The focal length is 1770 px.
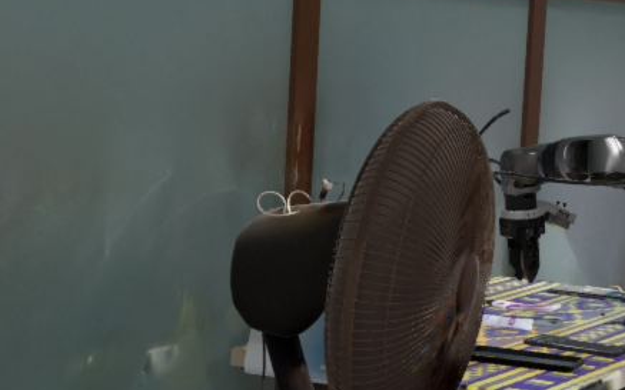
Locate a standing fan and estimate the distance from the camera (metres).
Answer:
(421,305), 2.048 metres

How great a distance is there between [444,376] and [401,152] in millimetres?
296

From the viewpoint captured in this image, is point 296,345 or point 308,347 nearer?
point 296,345

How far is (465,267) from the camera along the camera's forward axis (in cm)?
214.4

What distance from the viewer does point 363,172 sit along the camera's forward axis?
2.05m

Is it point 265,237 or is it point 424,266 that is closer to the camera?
point 424,266

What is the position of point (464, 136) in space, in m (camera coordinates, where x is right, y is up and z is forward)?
(0.185, 0.072, 2.160)

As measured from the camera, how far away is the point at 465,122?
2181mm

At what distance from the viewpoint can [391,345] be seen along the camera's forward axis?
201.8cm

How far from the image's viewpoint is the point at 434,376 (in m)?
2.12

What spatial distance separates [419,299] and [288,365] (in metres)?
0.28

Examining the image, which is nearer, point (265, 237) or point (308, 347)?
point (265, 237)

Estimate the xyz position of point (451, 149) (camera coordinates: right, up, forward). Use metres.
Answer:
(0.165, 0.054, 2.098)

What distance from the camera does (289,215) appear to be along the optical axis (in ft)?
7.32

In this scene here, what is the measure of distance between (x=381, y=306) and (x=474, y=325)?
27.7cm

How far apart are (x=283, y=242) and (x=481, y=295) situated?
270 mm

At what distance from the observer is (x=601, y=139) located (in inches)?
99.75

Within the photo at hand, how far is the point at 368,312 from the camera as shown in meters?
1.99

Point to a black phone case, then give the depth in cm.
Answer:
(541, 359), 265.9 cm
